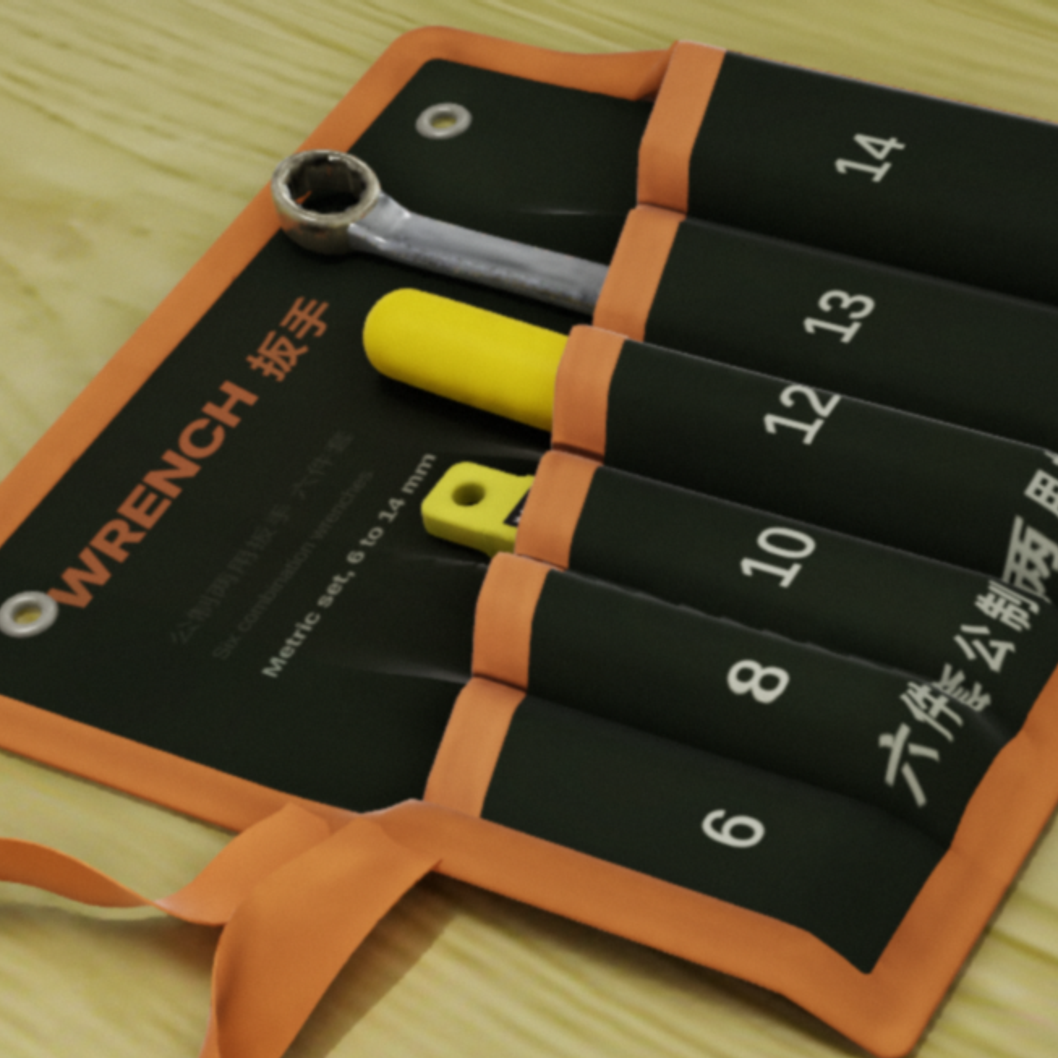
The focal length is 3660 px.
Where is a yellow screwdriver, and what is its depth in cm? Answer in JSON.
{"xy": [438, 344], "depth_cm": 66.0}
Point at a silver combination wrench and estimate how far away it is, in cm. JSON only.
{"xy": [342, 232], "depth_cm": 70.3}
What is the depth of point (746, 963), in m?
0.556
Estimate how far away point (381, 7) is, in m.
0.769
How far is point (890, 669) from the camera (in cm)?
59.3
